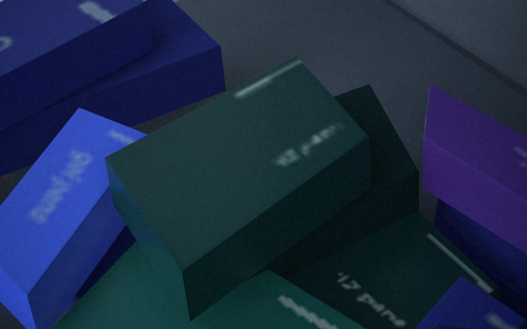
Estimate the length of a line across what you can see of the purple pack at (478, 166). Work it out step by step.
True span ≈ 3.7 cm
Edge pixels: (453, 207), (505, 125)
Span in the image = √((505 - 453)² + (207 - 125)²) = 97 px
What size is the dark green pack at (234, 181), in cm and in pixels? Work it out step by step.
True span ≈ 9.1 cm
Edge pixels: (140, 244), (345, 109)
Span in the image = √((345 - 140)² + (244 - 109)²) = 245 px
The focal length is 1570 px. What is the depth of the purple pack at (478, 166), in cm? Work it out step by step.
Depth = focal length · true span / span in the image = 1570 · 3.7 / 97 = 59.9 cm
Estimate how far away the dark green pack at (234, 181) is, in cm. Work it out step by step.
Depth = focal length · true span / span in the image = 1570 · 9.1 / 245 = 58.3 cm
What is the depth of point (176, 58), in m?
0.685
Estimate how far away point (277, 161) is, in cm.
56.7
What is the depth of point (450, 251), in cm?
59.8
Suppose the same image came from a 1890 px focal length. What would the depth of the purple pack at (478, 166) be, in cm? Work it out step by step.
Depth = focal length · true span / span in the image = 1890 · 3.7 / 97 = 72.1 cm
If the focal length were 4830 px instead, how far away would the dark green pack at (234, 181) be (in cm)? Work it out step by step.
Depth = focal length · true span / span in the image = 4830 · 9.1 / 245 = 179.4 cm
